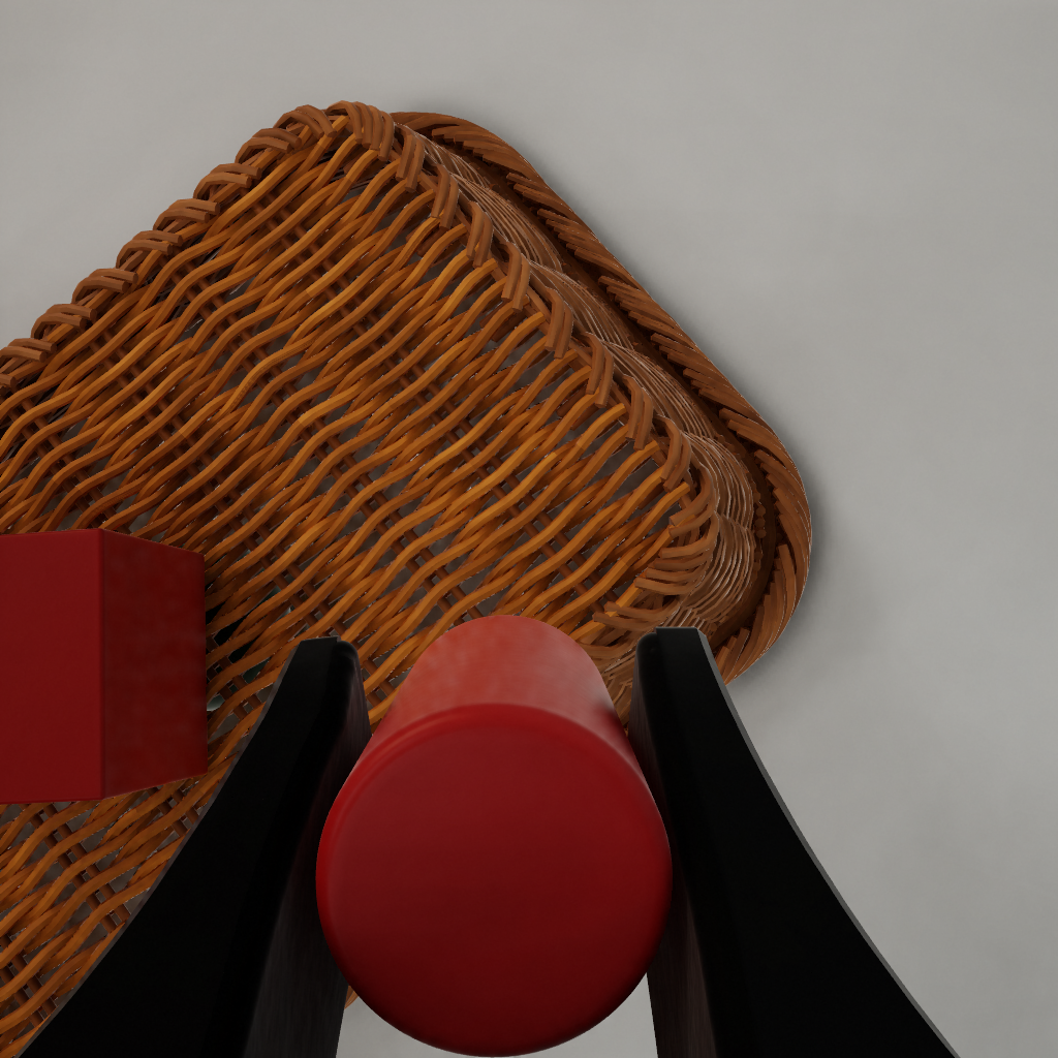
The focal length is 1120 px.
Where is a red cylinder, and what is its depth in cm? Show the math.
Position in the image: (529, 803)
Opposite edges: (358, 759), (662, 938)
Span in the image = sqrt((662 - 358)^2 + (938 - 759)^2) = 353 px
True span ≈ 2.6 cm
Depth = focal length * true span / span in the image = 1120 * 2.6 / 353 = 8.2 cm
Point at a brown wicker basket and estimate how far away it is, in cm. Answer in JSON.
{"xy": [726, 524], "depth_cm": 24.9}
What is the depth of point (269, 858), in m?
0.084
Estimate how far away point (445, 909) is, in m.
0.083
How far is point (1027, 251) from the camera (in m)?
0.299
